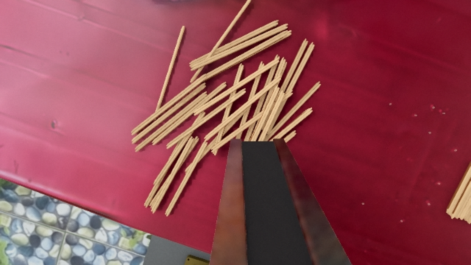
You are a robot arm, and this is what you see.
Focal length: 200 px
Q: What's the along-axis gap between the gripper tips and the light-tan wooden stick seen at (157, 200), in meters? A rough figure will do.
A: The light-tan wooden stick seen at (157, 200) is 0.02 meters ahead.
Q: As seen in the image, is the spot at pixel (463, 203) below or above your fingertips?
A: In the image, the spot at pixel (463, 203) is below the fingertips.
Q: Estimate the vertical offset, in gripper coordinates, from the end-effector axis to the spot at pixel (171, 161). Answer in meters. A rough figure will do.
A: For the arm to point straight at the spot at pixel (171, 161), its up/down shift in the gripper frame is 0.02 meters down.
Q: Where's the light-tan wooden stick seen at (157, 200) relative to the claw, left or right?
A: Left, that's it.
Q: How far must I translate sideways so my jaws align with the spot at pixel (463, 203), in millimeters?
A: For the spot at pixel (463, 203): 133 millimeters right.
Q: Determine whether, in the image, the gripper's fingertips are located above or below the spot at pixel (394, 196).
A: In the image, the gripper's fingertips are above the spot at pixel (394, 196).
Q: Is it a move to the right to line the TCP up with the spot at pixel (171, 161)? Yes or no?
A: no
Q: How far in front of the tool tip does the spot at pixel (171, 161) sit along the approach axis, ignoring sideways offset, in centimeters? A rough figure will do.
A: About 3 centimeters.
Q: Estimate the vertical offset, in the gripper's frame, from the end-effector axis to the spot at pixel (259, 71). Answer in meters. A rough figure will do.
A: The gripper's vertical error to the spot at pixel (259, 71), expressed in its own frame, is 0.03 meters up.
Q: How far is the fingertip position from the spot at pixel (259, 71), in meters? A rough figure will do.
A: The spot at pixel (259, 71) is 0.06 meters away.
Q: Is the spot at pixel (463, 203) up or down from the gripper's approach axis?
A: For pointing at the spot at pixel (463, 203), the required vertical shift in the end effector's frame is down.
